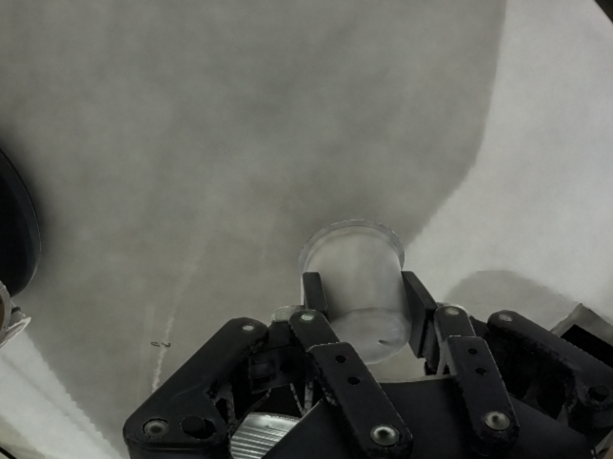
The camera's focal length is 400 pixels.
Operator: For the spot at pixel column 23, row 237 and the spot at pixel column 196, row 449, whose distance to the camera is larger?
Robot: the spot at pixel column 23, row 237
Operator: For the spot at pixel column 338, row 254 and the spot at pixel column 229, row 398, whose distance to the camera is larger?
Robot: the spot at pixel column 338, row 254
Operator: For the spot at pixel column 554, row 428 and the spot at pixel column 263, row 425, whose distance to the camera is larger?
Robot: the spot at pixel column 263, row 425
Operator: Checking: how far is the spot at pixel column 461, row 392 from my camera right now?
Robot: about 8.4 centimetres
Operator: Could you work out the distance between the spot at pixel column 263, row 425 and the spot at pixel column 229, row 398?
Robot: about 20.5 centimetres
